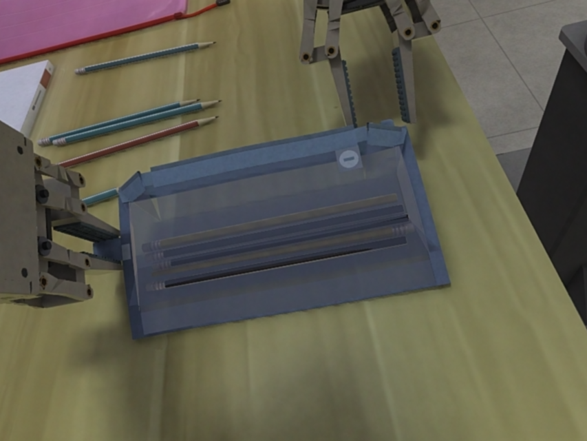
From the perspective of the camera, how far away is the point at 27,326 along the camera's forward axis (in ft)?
1.11

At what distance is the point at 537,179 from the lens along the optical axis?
578 mm

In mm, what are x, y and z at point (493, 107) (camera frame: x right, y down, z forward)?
(639, -361, 1348)

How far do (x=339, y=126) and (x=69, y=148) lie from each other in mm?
292

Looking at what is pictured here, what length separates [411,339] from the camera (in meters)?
0.27

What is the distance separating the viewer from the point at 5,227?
18.9 centimetres

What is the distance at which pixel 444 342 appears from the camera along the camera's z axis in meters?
0.26

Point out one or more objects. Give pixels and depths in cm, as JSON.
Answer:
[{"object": "blue pen pouch", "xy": [268, 199], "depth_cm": 29.6}, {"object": "black pencil", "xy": [336, 254], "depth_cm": 29.1}, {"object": "teal pencil", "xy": [171, 112], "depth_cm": 44.5}]

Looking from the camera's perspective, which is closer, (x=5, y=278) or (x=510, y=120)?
(x=5, y=278)

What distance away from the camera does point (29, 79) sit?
1.762ft

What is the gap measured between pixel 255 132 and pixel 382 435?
28.1 cm

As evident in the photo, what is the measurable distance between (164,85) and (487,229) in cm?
37.8

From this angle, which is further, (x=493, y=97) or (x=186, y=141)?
(x=493, y=97)

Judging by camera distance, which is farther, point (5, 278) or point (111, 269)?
point (111, 269)

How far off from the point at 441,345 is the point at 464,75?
141.7 centimetres

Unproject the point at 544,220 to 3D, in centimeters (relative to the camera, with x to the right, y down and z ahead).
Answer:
(34.7, -0.1, 58.3)

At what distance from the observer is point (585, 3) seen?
1.53 meters

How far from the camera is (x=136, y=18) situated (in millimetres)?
586
